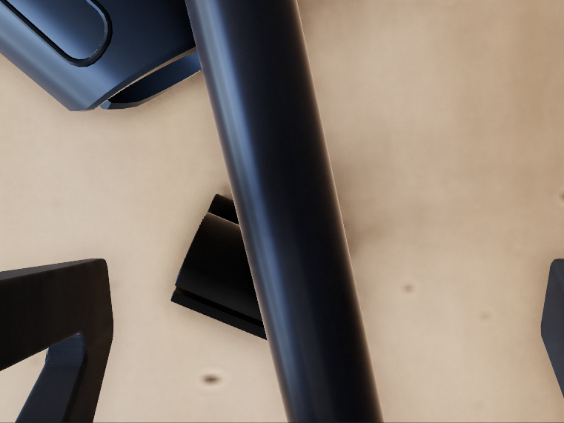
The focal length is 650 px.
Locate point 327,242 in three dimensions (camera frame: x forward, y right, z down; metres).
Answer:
(0.090, 0.006, 0.004)

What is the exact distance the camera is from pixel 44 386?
0.09 metres

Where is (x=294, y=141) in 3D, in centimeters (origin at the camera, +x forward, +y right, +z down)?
(8.7, 0.2, -0.9)

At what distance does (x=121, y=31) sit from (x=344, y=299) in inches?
2.01

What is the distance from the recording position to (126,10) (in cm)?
9.5

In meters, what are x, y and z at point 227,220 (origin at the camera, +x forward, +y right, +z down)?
(0.126, -0.011, 0.002)

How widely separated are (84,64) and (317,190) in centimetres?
4.0

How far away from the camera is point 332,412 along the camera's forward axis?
94mm

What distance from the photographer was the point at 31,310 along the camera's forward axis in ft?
0.25

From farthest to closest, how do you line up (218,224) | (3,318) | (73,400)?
(218,224), (73,400), (3,318)

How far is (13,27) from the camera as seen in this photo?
0.10 m

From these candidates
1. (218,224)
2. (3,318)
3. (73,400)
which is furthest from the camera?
(218,224)

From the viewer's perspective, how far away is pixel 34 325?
3.04 inches

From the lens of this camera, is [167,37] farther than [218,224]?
No

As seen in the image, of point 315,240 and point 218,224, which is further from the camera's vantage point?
point 218,224

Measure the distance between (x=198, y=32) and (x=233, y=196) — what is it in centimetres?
2.3

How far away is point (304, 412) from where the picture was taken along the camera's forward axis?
0.10 metres

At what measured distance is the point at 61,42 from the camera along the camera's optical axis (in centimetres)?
9.7

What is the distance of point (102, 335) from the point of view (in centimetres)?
10.4

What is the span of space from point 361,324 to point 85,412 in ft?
0.14

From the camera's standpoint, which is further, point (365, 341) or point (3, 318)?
point (365, 341)
